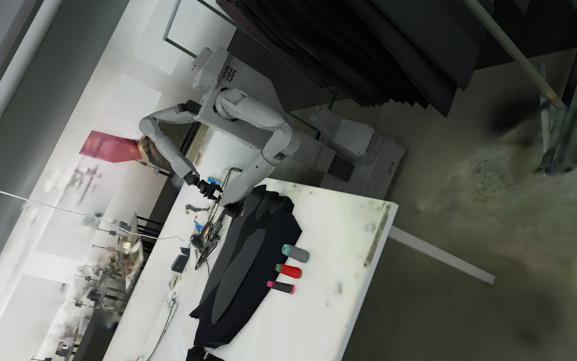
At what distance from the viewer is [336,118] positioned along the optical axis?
2.119 metres

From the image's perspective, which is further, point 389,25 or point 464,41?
point 464,41

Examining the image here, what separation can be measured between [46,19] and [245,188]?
129.1 centimetres

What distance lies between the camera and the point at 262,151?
1.409m

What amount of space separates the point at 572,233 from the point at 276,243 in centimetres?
120.9

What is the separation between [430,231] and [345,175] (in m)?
0.646

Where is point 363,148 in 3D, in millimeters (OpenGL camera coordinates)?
(472, 204, -2020)

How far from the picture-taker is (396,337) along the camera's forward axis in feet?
5.639

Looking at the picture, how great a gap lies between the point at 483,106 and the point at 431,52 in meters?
0.993

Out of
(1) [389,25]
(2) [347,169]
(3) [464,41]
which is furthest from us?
(2) [347,169]

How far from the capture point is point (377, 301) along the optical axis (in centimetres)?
190.9

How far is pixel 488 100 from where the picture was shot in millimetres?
1827

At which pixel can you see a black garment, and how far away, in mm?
(256, 241), 1607 mm

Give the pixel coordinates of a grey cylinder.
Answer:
[301, 254]

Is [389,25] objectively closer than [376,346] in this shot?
Yes

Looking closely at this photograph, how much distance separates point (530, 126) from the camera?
5.166ft

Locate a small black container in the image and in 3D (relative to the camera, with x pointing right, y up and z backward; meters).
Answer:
(178, 263), at (-0.897, -0.673, -2.597)

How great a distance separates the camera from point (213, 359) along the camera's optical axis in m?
1.572

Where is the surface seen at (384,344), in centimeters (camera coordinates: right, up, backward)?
(52.9, -90.4, -175.6)

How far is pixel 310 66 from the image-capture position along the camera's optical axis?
1512 millimetres
